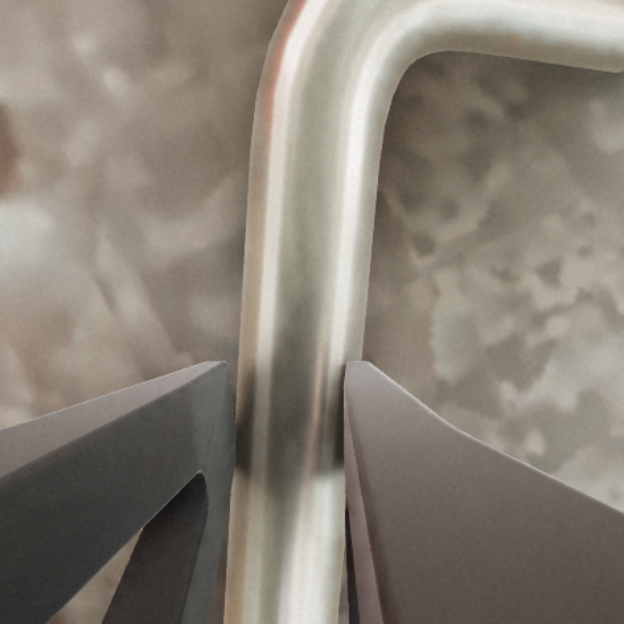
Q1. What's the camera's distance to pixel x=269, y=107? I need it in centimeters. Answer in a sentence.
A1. From the lens, pixel x=269, y=107 is about 6.7 centimeters away.

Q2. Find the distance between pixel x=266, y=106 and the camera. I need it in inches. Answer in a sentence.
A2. In camera coordinates, pixel x=266, y=106 has a depth of 2.6 inches.

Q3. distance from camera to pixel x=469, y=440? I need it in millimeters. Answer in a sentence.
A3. Looking through the camera, pixel x=469, y=440 is about 34 millimeters away.

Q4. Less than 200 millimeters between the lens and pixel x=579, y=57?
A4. Yes

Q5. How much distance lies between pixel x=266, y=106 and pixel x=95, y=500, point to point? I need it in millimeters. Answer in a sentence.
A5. Measured point to point, pixel x=266, y=106 and pixel x=95, y=500 are 47 millimeters apart.

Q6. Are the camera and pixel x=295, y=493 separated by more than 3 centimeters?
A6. Yes

